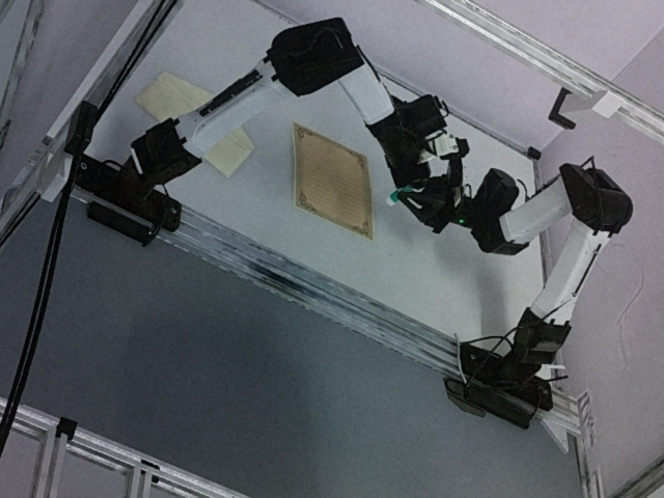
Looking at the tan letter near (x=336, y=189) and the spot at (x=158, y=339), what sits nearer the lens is the spot at (x=158, y=339).
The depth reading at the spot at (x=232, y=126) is 2.6 m.
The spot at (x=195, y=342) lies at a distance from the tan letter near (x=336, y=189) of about 0.6 m.
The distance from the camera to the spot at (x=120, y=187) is 2.6 m.
